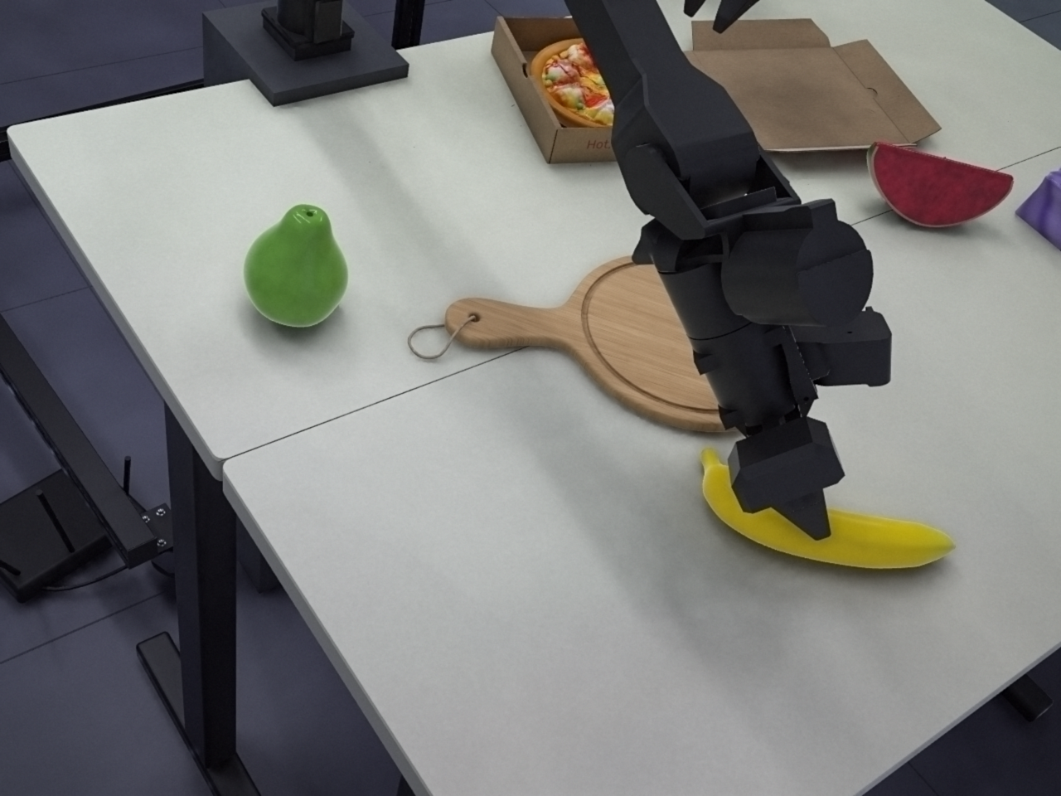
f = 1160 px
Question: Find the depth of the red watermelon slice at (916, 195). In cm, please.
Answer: ~106.4 cm

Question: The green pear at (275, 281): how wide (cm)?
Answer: ~7.4 cm

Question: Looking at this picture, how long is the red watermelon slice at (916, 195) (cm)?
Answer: ~12.7 cm

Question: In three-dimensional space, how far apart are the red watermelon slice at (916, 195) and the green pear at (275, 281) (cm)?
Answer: ~60.1 cm

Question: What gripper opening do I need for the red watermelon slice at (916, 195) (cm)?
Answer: ~6.4 cm

